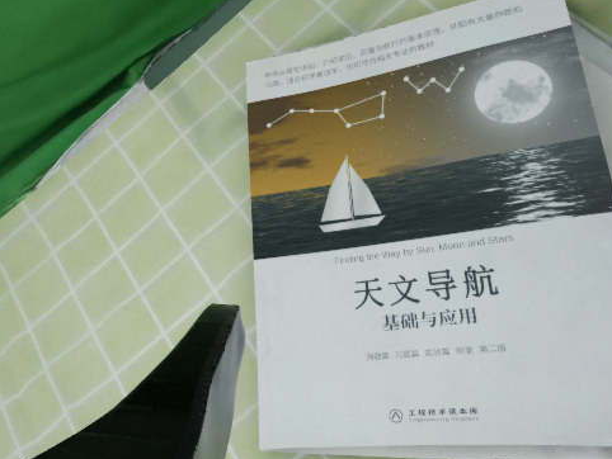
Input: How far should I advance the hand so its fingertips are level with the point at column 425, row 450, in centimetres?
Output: ~10.8 cm
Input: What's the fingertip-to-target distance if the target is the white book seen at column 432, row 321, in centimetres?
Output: ~16.8 cm
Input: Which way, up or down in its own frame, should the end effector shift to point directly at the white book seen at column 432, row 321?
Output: Down
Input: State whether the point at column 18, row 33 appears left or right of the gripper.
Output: Left
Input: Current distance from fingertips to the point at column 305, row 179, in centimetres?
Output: ~21.5 cm
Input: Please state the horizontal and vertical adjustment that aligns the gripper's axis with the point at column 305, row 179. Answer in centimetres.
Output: Left: 2.5 cm; down: 3.6 cm
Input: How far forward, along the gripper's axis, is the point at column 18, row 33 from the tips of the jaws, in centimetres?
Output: ~30.5 cm
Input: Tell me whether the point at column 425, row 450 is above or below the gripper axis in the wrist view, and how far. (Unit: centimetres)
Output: Down: 14.4 cm
